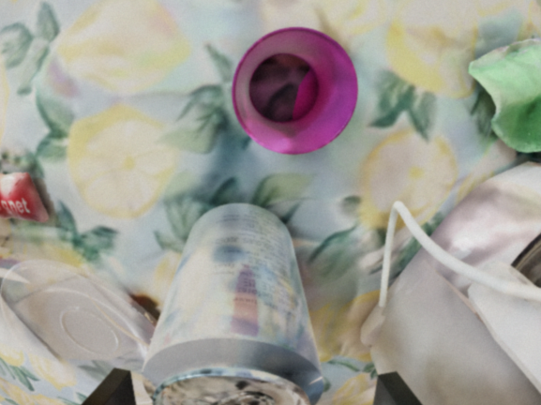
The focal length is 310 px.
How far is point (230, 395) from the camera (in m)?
0.08
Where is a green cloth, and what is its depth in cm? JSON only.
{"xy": [539, 84], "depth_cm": 14.6}
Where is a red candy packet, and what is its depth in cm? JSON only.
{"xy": [8, 190], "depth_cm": 17.2}
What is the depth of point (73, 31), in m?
0.16
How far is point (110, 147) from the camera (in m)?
0.18
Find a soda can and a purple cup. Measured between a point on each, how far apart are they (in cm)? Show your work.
Soda can: at (226, 364), depth ~ 7.9 cm
Purple cup: at (327, 73), depth ~ 15.0 cm
Offset in the image plane ~ 11.3 cm
Depth offset = 15.0 - 7.9 = 7.1 cm
Straight-line distance = sqrt(offset in the image plane**2 + depth offset**2) = sqrt(11.3**2 + 7.1**2) = 13.3 cm
